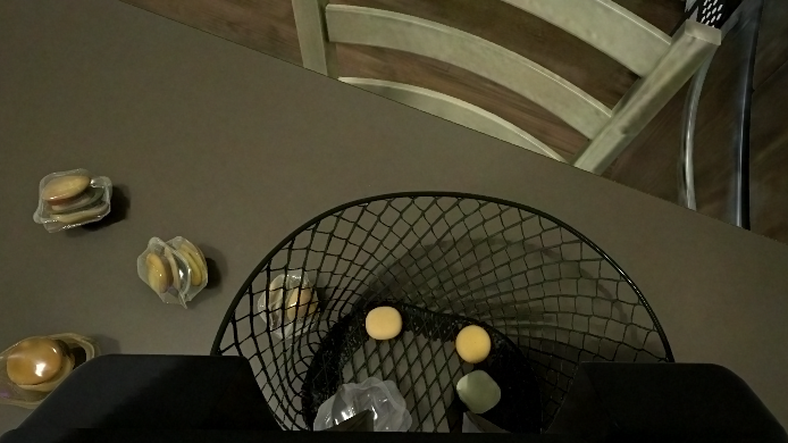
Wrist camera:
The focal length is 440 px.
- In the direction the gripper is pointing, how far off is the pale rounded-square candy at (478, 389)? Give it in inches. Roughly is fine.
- 3 inches
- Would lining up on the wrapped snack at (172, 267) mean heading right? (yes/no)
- no
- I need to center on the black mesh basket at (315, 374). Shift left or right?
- left
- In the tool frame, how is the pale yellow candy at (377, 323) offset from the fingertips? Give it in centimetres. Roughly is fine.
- 3 centimetres to the left / 5 centimetres down / 11 centimetres forward
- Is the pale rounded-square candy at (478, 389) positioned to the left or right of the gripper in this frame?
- right
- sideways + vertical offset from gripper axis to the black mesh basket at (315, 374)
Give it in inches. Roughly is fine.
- 3 inches to the left / 3 inches down
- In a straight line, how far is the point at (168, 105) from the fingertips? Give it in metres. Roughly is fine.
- 0.33 metres
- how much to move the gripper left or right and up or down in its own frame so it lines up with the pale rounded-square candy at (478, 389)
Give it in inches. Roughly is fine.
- 1 inch to the right / 3 inches down
